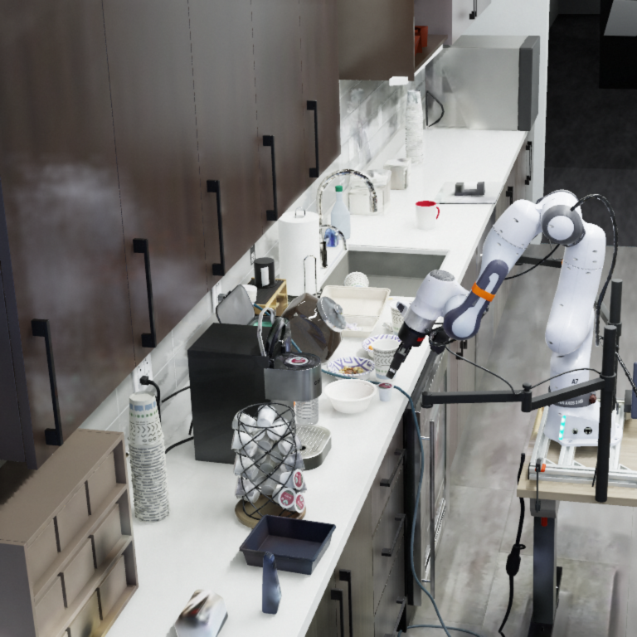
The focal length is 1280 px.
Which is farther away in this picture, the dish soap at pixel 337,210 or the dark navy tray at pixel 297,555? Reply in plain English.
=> The dish soap, by depth.
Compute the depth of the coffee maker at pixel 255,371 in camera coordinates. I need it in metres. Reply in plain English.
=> 3.32 metres from the camera.
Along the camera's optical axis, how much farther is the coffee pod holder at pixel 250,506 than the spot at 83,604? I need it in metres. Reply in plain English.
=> Looks like 0.59 metres.
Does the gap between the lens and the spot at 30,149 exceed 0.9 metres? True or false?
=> true
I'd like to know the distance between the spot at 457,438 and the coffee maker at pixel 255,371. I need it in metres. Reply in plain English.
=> Around 1.93 metres, point to point.
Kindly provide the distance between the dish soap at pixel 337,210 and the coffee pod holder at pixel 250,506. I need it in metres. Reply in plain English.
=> I'd say 2.23 metres.
